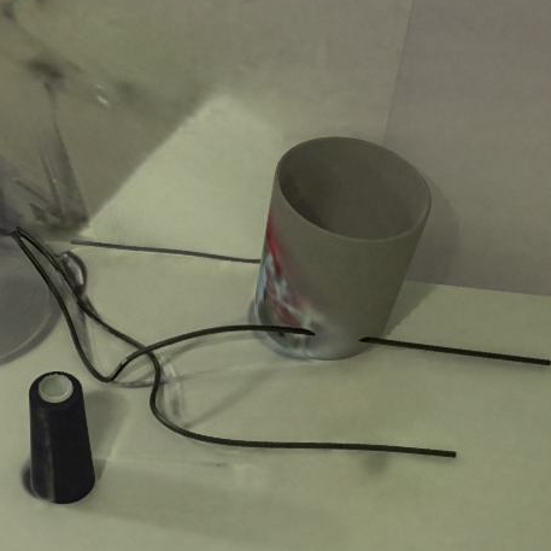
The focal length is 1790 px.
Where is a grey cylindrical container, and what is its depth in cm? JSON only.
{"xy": [349, 210], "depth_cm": 172.2}
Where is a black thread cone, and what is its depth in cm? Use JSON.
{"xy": [56, 421], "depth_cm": 146.3}
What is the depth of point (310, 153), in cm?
166.9
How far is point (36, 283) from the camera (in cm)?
171.0
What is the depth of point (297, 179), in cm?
168.1
